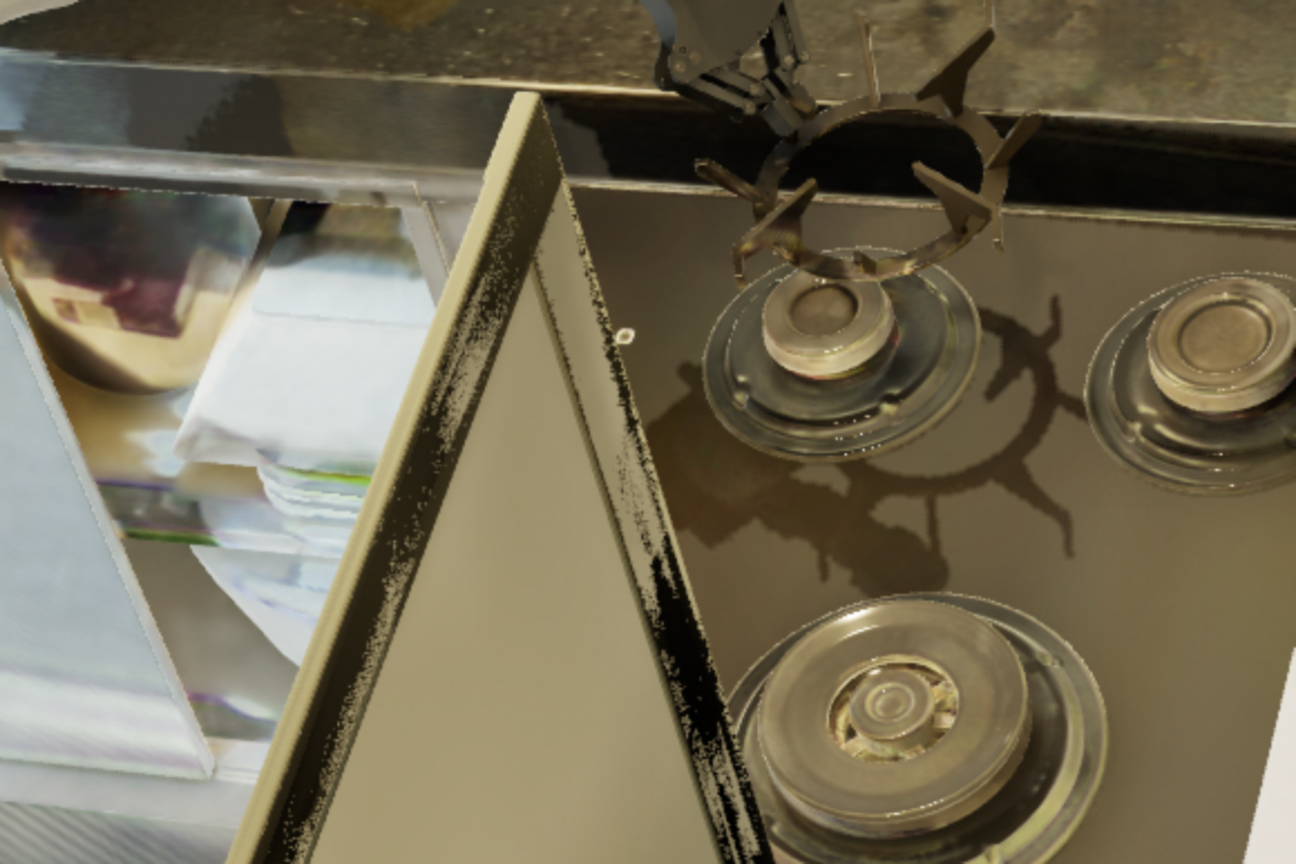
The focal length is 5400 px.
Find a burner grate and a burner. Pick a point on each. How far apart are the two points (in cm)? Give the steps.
Burner grate: at (935, 94), depth ≈ 282.1 cm
Burner: at (1212, 407), depth ≈ 274.9 cm
Difference in the image plane ≈ 21.1 cm
Depth difference = 282.1 - 274.9 = 7.2 cm
Straight-line distance = sqrt(difference in the image plane^2 + depth difference^2) = sqrt(21.1^2 + 7.2^2) = 22.3 cm
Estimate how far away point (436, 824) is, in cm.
131.0
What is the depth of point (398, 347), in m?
3.369
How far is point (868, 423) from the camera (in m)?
2.821
